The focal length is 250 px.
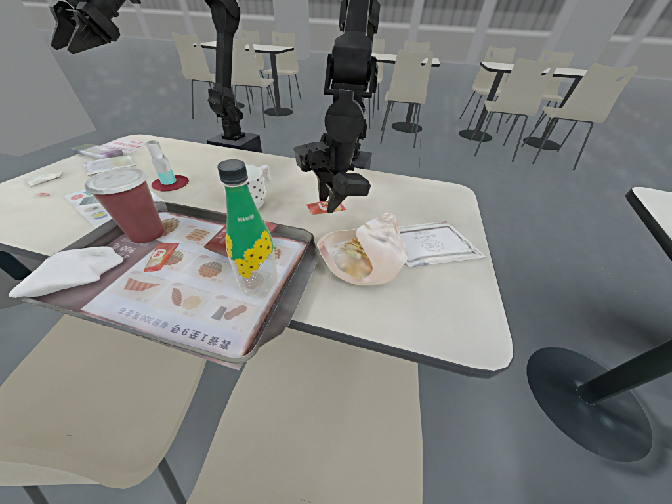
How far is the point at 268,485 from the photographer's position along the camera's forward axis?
19.24 inches

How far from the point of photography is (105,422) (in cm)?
55.1

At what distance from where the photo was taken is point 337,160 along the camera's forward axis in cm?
46.7

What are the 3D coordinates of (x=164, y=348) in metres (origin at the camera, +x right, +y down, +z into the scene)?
(-0.453, 0.255, 0.665)

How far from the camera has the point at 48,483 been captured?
407 millimetres

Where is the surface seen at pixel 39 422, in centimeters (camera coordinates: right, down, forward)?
(-64.3, 37.1, 54.6)

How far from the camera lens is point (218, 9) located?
0.75 meters

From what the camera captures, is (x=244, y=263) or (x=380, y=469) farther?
(x=380, y=469)

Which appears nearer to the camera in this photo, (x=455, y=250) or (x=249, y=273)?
(x=249, y=273)

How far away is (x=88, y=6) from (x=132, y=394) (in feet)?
2.70

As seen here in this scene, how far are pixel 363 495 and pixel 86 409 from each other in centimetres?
63.1

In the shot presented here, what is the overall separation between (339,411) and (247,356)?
36.4 centimetres

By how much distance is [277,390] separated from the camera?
0.60 m

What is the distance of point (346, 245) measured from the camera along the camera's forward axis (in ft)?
1.59

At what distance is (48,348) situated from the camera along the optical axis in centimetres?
65.3

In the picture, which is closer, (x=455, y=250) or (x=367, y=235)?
(x=367, y=235)

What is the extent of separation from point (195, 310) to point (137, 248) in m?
0.21
